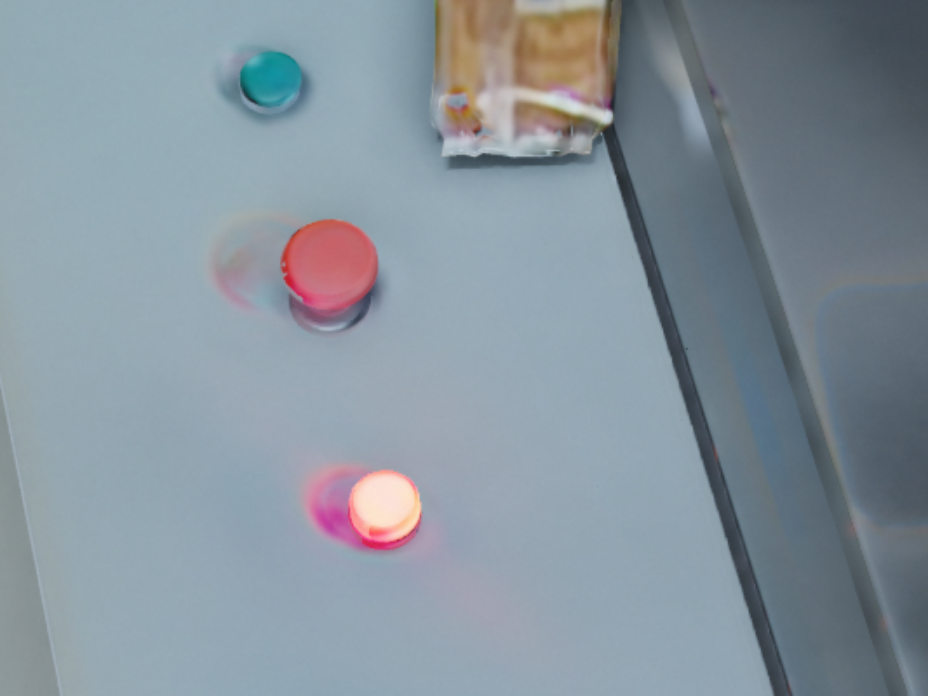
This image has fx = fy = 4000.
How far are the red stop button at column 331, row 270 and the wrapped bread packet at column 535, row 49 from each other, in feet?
0.4
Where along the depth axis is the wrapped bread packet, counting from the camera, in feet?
5.2
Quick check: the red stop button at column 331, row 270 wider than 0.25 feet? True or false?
False.
